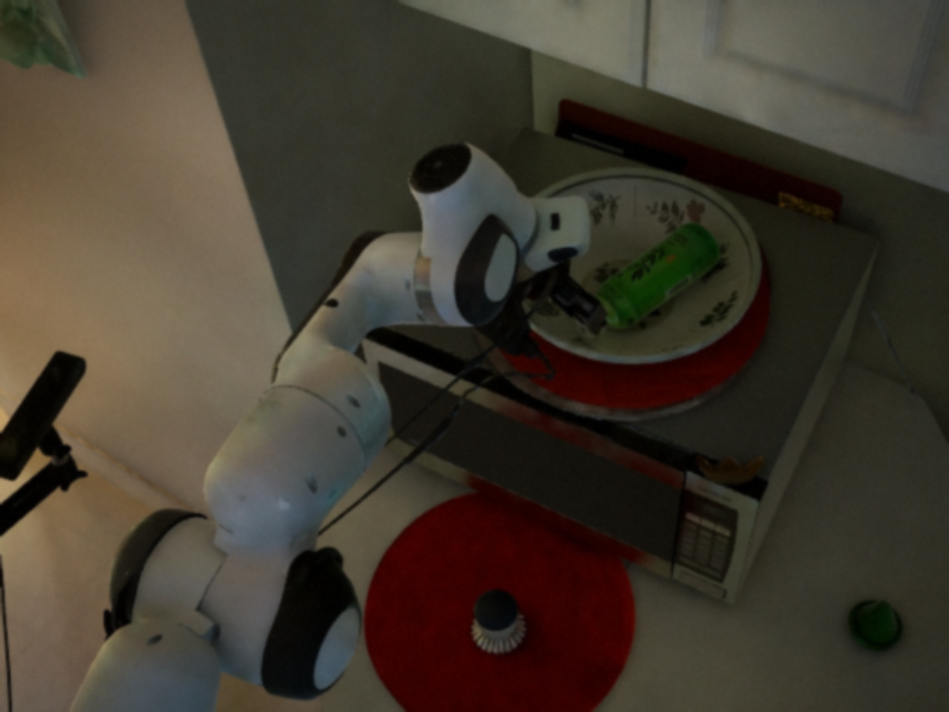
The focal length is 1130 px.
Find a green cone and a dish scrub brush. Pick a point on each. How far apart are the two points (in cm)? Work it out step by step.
Green cone: pixel (884, 623), depth ≈ 145.9 cm
Dish scrub brush: pixel (498, 634), depth ≈ 148.7 cm
Difference across the image ≈ 49.9 cm
Depth difference = 148.7 - 145.9 = 2.8 cm
Straight-line distance = √(difference across the image² + depth difference²) = √(49.9² + 2.8²) = 50.0 cm
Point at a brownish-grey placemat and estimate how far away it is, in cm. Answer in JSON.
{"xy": [622, 411], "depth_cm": 136.5}
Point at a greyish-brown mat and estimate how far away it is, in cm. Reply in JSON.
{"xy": [694, 404], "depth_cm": 136.9}
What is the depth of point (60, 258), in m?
1.761
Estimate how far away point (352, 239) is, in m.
1.481
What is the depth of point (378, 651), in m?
1.531
